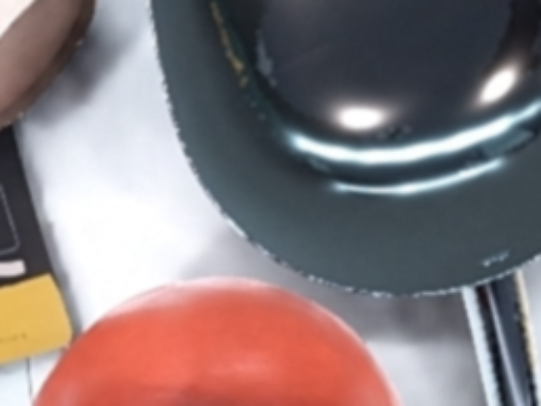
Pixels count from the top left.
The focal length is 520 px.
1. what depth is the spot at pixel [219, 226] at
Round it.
16 centimeters
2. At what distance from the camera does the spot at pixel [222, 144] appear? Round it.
13 centimeters
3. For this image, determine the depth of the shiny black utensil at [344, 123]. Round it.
15 centimeters
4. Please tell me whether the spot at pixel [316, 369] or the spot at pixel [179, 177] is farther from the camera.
the spot at pixel [179, 177]
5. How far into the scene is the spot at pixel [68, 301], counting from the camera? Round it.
16 centimeters
